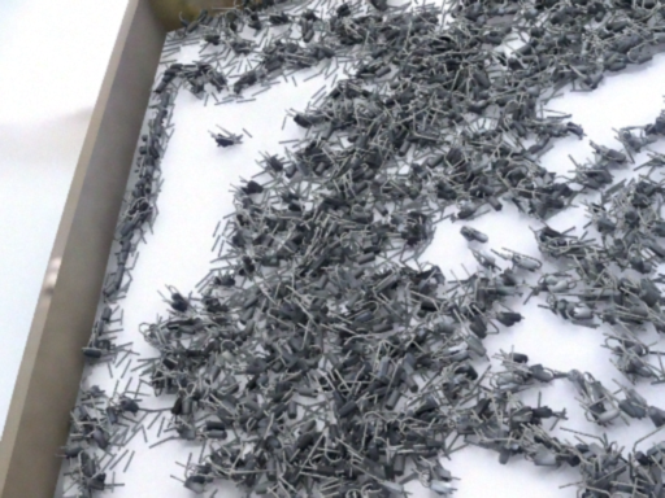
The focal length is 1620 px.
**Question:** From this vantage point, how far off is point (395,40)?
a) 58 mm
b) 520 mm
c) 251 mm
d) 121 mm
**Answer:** b) 520 mm

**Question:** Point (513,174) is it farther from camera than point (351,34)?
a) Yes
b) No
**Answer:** b) No

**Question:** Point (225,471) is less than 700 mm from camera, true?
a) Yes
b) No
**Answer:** a) Yes

